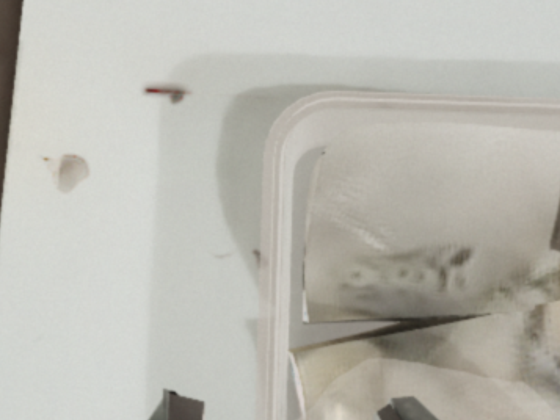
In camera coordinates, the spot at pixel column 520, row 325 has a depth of 20.4 centimetres.
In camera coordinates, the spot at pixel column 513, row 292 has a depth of 20.3 centimetres.
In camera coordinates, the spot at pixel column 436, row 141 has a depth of 19.9 centimetres.
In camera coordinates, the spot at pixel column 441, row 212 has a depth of 19.8 centimetres.
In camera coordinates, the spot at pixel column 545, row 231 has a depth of 20.1 centimetres.
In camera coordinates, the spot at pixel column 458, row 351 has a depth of 20.4 centimetres.
